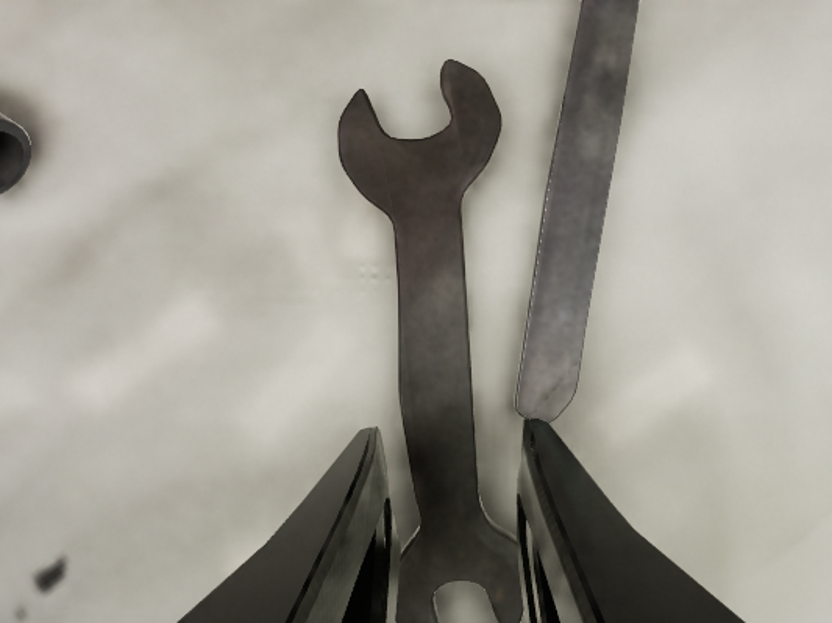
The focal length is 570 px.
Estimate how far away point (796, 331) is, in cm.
12.4
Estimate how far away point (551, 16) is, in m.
0.126
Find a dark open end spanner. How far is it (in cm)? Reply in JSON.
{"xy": [398, 178], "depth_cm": 12.0}
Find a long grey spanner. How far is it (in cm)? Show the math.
Position in the image: (584, 185)
Edge pixels: (543, 202), (605, 212)
Apparent size = sqrt((605 - 543)^2 + (212 - 202)^2) = 63 px
Real size ≈ 1.3 cm
Depth = focal length * real size / apparent size = 570 * 1.3 / 63 = 11.8 cm
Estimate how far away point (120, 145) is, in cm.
12.6
